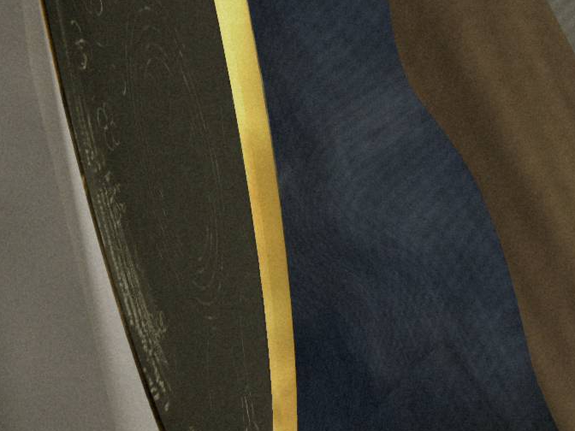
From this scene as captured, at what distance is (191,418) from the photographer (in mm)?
269

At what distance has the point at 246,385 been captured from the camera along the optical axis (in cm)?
18.4

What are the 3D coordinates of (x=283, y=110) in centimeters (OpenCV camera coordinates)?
(-0.1, -2.8, 14.3)

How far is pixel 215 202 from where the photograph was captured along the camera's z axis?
18.5 centimetres

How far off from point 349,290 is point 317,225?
0.03 m

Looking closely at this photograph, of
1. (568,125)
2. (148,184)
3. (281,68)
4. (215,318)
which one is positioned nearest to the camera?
(568,125)

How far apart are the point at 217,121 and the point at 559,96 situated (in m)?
0.09

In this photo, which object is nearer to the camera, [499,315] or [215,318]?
[499,315]

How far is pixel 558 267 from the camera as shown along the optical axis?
114mm

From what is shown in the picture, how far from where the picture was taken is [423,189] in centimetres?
12.9

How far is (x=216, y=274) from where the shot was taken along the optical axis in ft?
0.68

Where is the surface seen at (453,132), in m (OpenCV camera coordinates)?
(0.041, -0.020, 0.130)

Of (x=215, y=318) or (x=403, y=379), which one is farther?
(x=215, y=318)

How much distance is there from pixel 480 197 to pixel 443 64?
3.3 cm

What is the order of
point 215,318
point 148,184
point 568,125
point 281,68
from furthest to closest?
point 148,184 → point 215,318 → point 281,68 → point 568,125

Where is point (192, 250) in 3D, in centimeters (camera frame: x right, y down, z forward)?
(-4.2, 1.6, 23.7)

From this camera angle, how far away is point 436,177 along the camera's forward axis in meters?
0.13

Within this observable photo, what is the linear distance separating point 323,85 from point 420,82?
2.5 cm

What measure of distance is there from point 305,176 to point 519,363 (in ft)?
0.23

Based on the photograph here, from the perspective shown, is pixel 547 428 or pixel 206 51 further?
pixel 206 51

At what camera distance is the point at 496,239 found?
0.413 feet

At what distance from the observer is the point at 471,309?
12.8 centimetres

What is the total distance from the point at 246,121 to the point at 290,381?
0.04 metres
